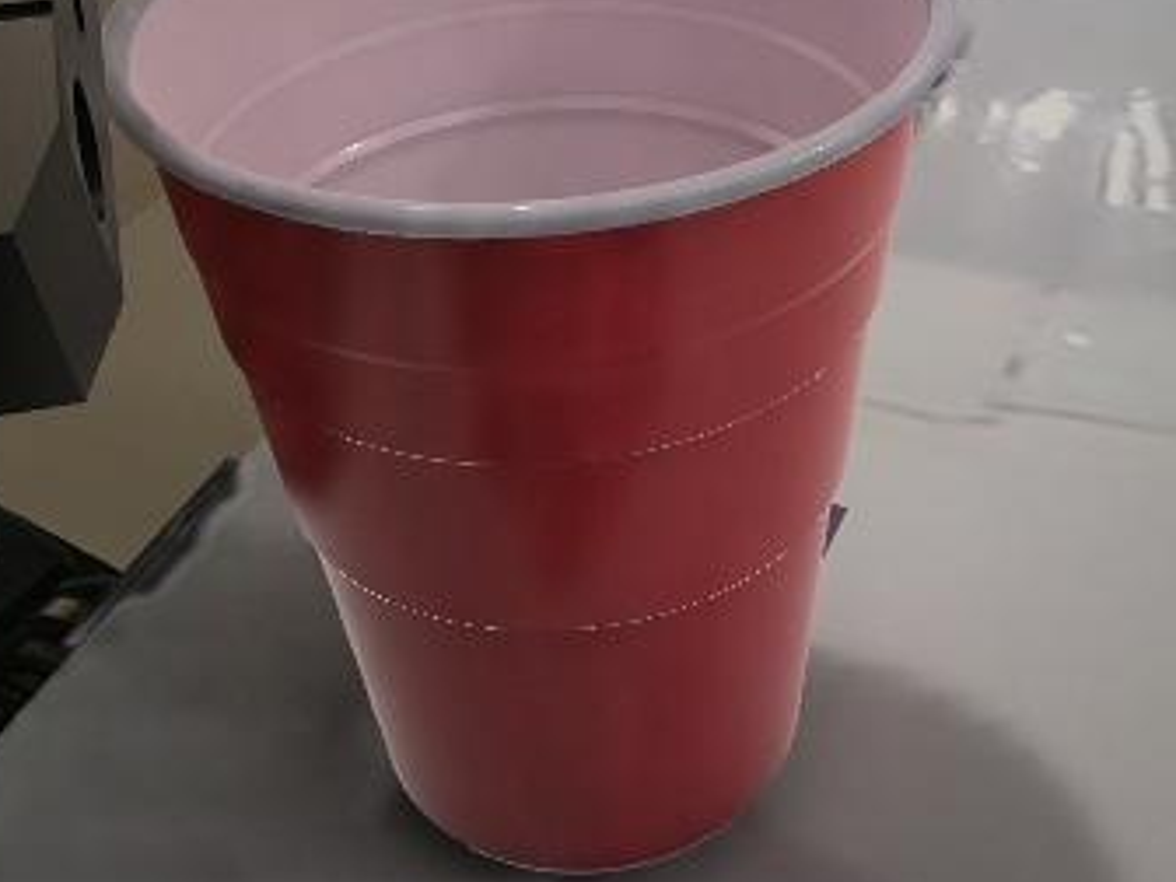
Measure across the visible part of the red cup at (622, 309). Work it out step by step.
Actual size: about 7.5 cm
Edge pixels: (276, 460), (902, 188)
Size in pixels = sqrt((902 - 276)^2 + (460 - 188)^2) = 683 px
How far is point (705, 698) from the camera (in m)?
0.220
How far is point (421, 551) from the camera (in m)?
0.198
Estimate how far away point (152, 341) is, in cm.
165.1
